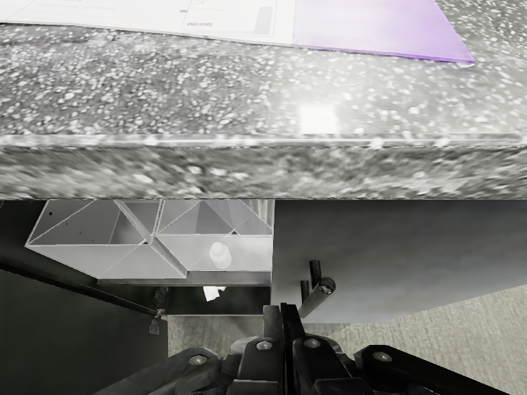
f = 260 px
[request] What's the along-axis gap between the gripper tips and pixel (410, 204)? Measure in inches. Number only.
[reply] 0.6
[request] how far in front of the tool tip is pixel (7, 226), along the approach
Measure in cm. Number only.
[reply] 15.9
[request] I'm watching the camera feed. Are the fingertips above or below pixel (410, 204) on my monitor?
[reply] below
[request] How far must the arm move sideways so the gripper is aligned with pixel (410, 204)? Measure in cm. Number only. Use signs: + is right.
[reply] 7.3
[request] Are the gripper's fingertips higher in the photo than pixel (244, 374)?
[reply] yes
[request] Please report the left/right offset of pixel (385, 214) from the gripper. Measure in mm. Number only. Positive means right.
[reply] 64
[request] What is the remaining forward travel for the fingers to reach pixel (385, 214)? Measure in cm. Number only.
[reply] 2.7
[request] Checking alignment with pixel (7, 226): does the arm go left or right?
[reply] left
